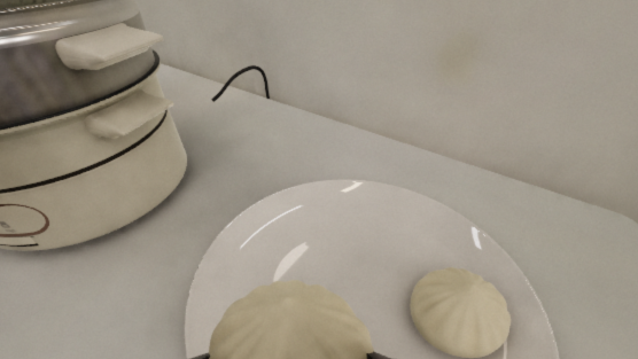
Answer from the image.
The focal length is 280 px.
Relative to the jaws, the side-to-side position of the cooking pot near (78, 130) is 20.8 centimeters left.
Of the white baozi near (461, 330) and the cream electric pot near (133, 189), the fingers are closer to the white baozi.
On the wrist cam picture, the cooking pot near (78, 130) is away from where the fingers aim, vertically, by 16.3 centimeters up.
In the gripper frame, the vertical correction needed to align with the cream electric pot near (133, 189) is 11.9 centimeters up.
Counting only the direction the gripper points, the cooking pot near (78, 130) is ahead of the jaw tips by 11.7 centimeters.
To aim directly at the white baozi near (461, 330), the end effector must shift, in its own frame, down.
